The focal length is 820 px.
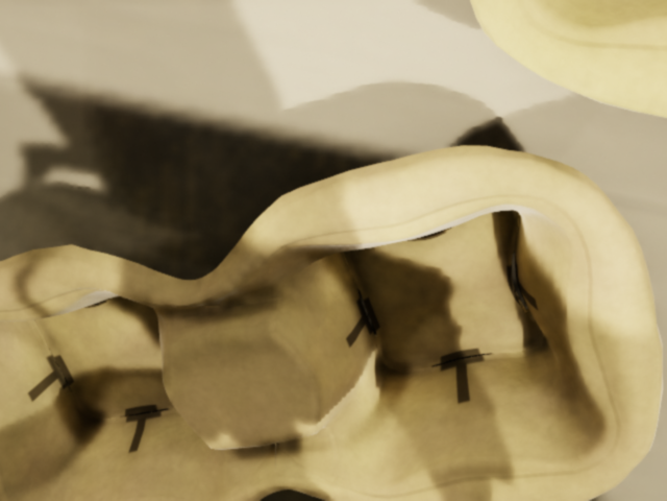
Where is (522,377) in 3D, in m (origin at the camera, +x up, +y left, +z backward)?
(-0.037, -0.056, -0.244)

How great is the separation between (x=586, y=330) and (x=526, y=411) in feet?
0.137

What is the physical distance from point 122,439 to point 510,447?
132 millimetres

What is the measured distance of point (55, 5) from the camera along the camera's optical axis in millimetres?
233

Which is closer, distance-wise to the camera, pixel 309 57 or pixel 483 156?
pixel 483 156

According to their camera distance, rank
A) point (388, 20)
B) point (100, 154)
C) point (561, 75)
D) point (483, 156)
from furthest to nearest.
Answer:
point (100, 154) → point (388, 20) → point (483, 156) → point (561, 75)

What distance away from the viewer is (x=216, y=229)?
259 millimetres

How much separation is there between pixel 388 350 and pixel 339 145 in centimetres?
6.8

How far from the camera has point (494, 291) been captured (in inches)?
9.43

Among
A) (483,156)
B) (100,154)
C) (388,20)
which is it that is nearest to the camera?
(483,156)

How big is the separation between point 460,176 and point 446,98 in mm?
48

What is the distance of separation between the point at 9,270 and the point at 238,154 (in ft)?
0.238

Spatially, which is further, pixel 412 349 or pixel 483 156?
pixel 412 349

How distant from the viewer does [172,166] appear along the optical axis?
0.251 m

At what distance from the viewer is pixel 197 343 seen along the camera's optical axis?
22.6 cm

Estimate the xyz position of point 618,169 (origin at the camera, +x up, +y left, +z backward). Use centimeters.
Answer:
(2.3, -8.0, -23.3)

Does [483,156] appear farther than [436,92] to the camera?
No

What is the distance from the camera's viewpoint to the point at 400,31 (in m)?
0.223

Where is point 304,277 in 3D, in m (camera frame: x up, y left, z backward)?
(-0.007, 0.008, -0.230)

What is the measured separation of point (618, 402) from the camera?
21.1cm

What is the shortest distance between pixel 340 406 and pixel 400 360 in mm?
30

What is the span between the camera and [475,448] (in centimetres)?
23.4

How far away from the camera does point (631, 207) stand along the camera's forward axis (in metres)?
0.237
